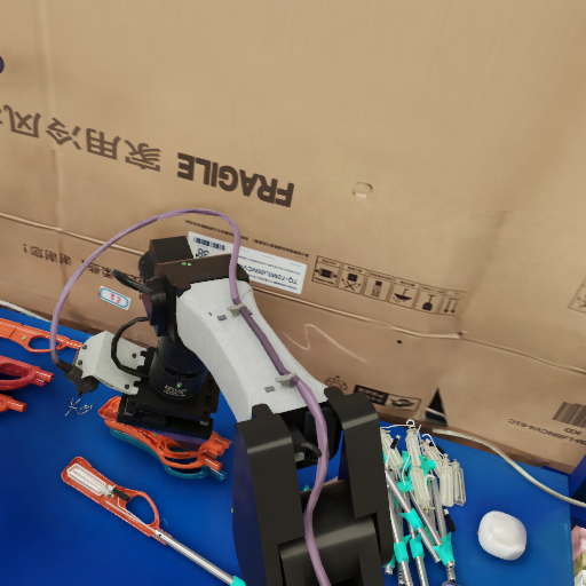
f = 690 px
Query: Tell me how far into the scene the tank @ <460, 498> sits, measured from the camera. Use cm. Tell me briefly.
Result: The tank @ <460, 498> lies at roughly 85.3 centimetres from the camera.
Query: What's the depth to the silver nozzle tube @ <160, 536> in cm? Use a full sentence.
Result: Judging by eye, the silver nozzle tube @ <160, 536> is 75.9 centimetres from the camera.
Query: Distance of the white round case @ <505, 533> from camera < 40 centimetres? Answer yes or no.
Result: no
Query: From the camera's point of view, which is nearer: the point at <275, 36> or the point at <127, 490>? Use a full sentence.
Result: Between the point at <275, 36> and the point at <127, 490>, the one that comes first in depth is the point at <275, 36>.
Query: Is the point at <453, 216> further back in the scene than the point at <160, 279>? Answer yes or no.
Result: yes
Query: How far from the white round case @ <505, 533> is the tank @ <460, 498> in cm? Use a full sentence.
Result: The real-world distance between the tank @ <460, 498> and the white round case @ <505, 533> is approximately 6.9 centimetres.
Query: I'd like the distance from the camera to the point at <13, 168>. Use cm. Answer in a sentence.
Result: The distance between the camera and the point at <13, 168> comes out to 81.4 centimetres.
